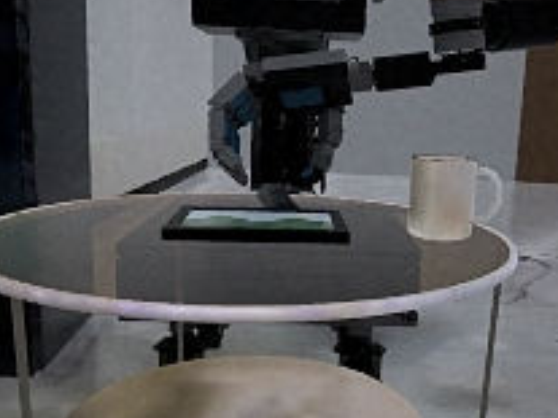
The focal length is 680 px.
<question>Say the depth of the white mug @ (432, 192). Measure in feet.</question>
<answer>2.5 ft</answer>
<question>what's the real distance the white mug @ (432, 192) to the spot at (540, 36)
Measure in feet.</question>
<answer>1.2 ft</answer>
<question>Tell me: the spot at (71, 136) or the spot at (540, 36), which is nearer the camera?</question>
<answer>The spot at (540, 36)</answer>
